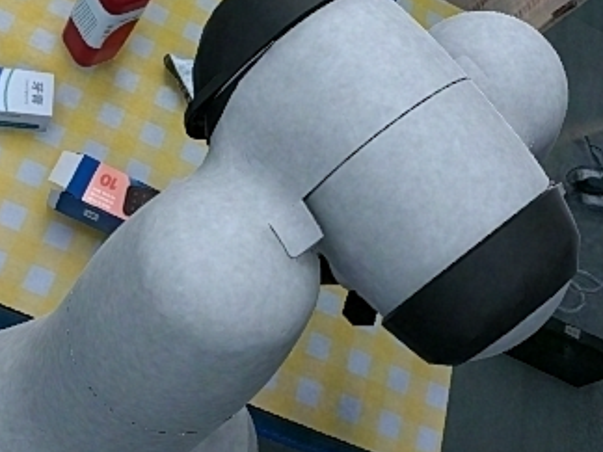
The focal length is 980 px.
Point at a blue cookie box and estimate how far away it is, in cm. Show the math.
Location: (120, 198)
Endpoints: (85, 222), (112, 167)
Apparent size = √((112 − 85)² + (222 − 167)²) = 61 px
Actual size ≈ 6.7 cm
Distance from the camera = focal length × actual size ÷ apparent size = 980 × 6.7 ÷ 61 = 107.6 cm
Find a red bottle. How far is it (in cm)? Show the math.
Location: (93, 10)
Endpoints: (77, 0), (131, 31)
Apparent size = √((131 − 77)² + (31 − 0)²) = 62 px
Actual size ≈ 7.0 cm
Distance from the camera = focal length × actual size ÷ apparent size = 980 × 7.0 ÷ 62 = 110.6 cm
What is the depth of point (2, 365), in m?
0.56
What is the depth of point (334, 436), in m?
1.11
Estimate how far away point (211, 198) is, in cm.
44.1
